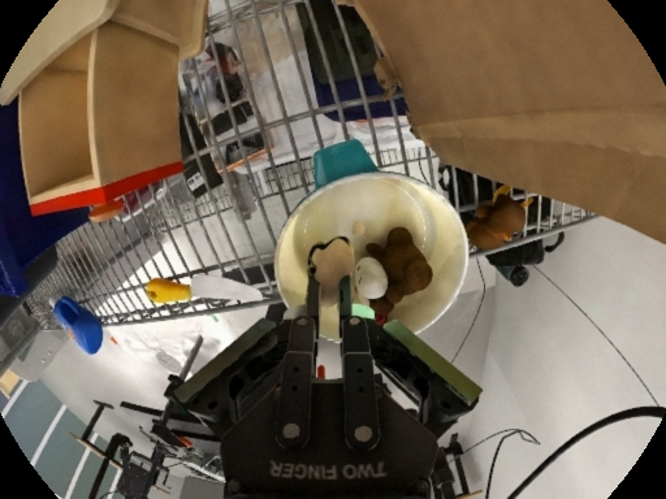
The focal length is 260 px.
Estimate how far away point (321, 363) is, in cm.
133.0
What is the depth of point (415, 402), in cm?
11.0
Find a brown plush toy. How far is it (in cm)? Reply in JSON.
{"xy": [483, 228], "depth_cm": 18.4}
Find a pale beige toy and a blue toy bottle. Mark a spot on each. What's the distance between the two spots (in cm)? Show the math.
Pale beige toy: pixel (320, 260), depth ≈ 15.7 cm
Blue toy bottle: pixel (76, 316), depth ≈ 23.6 cm
Difference across the image ≈ 39.3 cm
Depth difference = 23.6 - 15.7 = 7.9 cm
Total distance = √(difference across the image² + depth difference²) = √(39.3² + 7.9²) = 40.1 cm
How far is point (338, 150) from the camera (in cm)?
13.0
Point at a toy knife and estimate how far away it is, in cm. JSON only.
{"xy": [215, 285], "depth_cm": 22.5}
